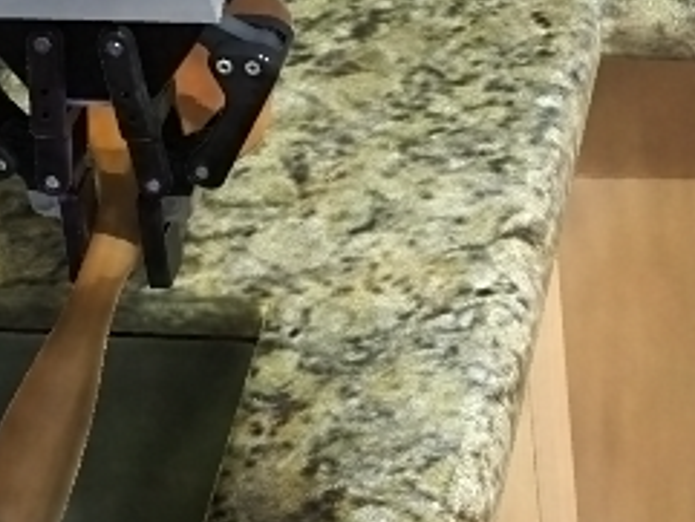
How far is the spot at pixel (266, 67) from me, looking through this camera, in feet? I'd say 5.3 feet.
If I drew a straight line from the spot at pixel (307, 108) to the spot at pixel (344, 509), how long would it be, in feet? Straight line: 0.8 feet.
Give the depth of the spot at pixel (162, 79) relative to the camera. [feet] Maybe 5.3 feet.
